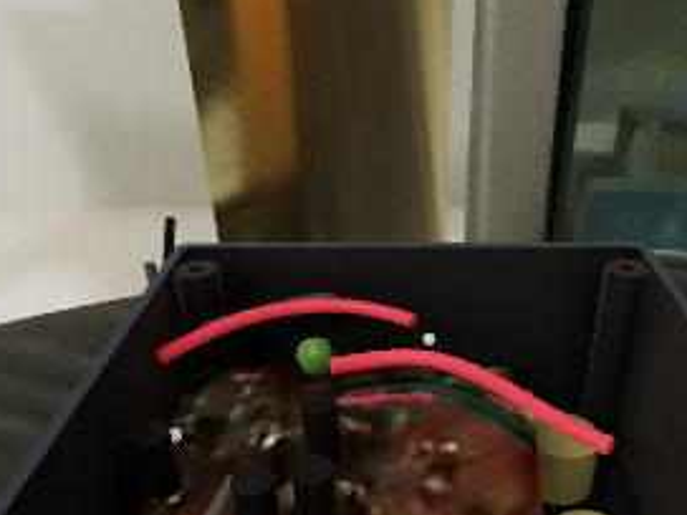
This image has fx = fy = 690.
* **nearer the camera, point column 89, row 407 or point column 160, row 415:** point column 89, row 407
* **point column 256, row 387 observed depth (millimetres):** 127
* **depth reading for point column 445, row 410 (millimetres):** 117
* **distance camera to point column 142, row 339 (millimetres):** 115
